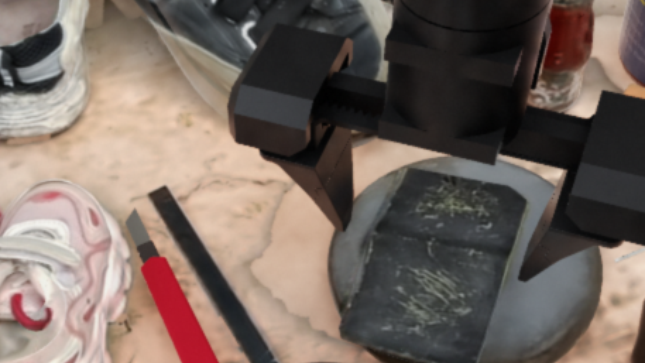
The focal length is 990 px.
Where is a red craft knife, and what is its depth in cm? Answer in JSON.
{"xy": [196, 348], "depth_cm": 51.1}
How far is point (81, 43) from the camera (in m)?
0.63
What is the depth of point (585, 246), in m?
0.41
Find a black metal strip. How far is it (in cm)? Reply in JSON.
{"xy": [246, 329], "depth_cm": 52.1}
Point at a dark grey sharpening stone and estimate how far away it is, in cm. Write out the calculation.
Position in the image: (455, 263)
Opposite edges: (367, 243), (502, 288)
Apparent span = √((502 - 367)² + (288 - 243)²) = 142 px
Actual span ≈ 7.0 cm
Distance = focal length × actual span / apparent span = 990 × 7.0 / 142 = 48.8 cm
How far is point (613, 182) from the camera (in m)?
0.38
